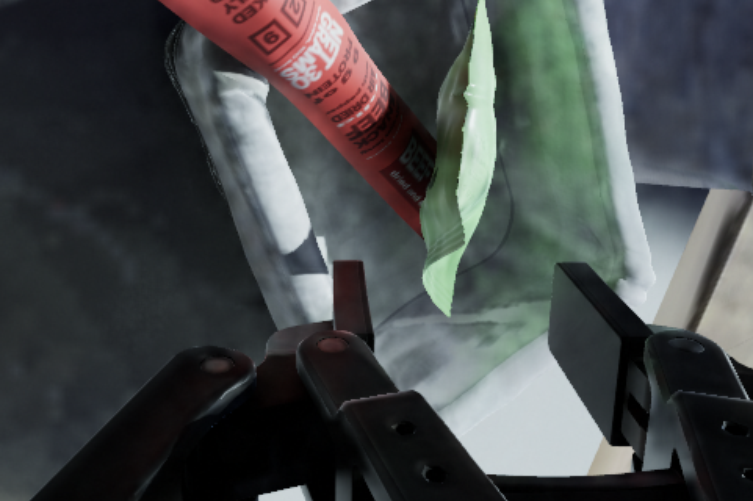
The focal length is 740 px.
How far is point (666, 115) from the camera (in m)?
0.411
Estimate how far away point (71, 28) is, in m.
0.258
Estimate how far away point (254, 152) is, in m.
0.205
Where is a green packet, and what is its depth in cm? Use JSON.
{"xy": [468, 93], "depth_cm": 23.4}
